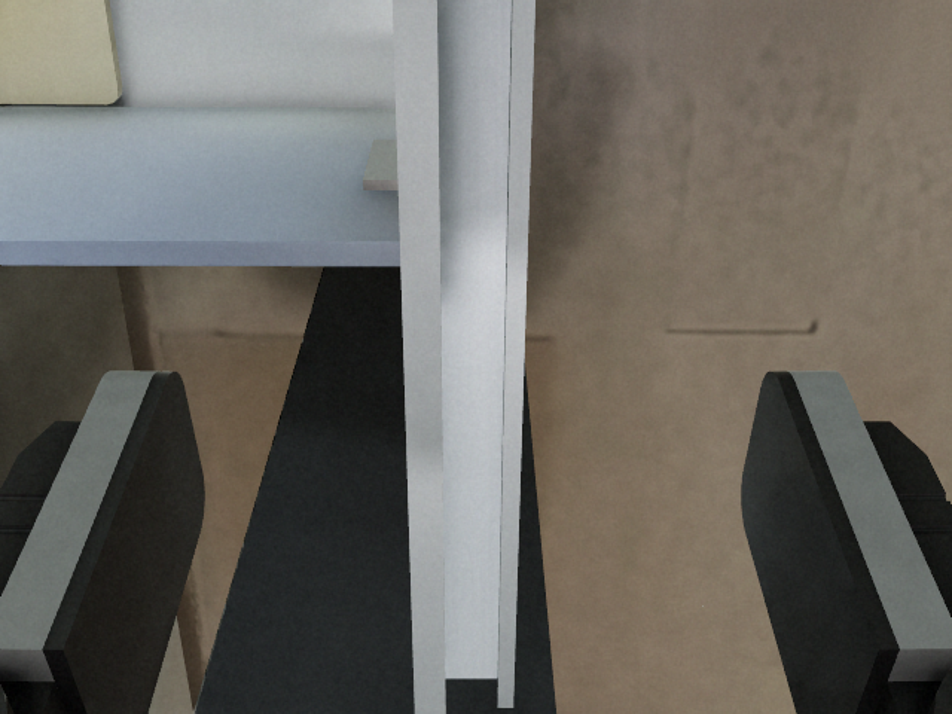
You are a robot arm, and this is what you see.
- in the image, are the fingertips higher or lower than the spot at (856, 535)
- Higher
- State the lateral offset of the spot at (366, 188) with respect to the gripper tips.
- 4.0 cm left
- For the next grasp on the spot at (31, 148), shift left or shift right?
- Left
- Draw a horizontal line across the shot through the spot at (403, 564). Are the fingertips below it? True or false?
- False
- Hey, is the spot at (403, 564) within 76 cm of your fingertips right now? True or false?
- True
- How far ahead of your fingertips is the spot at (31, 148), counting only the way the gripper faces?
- 30.7 cm
